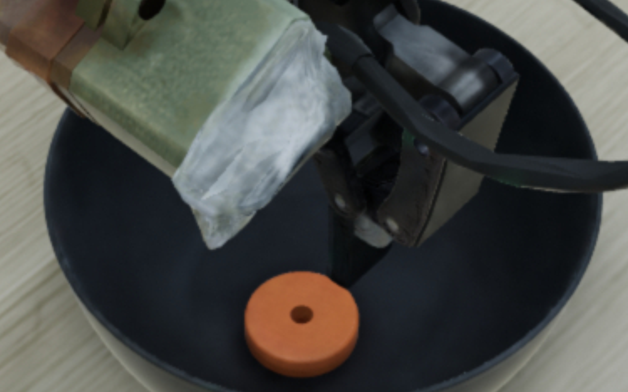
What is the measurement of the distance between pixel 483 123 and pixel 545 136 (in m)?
0.16

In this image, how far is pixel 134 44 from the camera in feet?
1.04

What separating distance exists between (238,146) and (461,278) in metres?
0.29

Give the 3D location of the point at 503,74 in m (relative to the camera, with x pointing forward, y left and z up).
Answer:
(0.415, -0.045, 0.029)

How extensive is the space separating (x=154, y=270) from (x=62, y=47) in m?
0.27

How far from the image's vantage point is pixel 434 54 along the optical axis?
416 mm

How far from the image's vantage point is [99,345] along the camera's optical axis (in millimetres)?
576

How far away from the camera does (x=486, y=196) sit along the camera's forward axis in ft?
1.96

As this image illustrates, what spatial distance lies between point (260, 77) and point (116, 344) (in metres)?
0.21

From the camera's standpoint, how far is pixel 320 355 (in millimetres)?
556

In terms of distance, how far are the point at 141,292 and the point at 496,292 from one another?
0.12 metres

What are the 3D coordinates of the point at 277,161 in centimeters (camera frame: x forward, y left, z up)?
(31.1, 0.7, 0.6)

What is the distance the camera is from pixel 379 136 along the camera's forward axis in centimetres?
47.1

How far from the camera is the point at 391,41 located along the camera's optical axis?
417 mm

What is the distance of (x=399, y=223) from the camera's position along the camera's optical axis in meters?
0.45

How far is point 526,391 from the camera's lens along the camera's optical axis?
0.57 m

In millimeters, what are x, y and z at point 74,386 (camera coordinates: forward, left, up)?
(566, 77, -61)
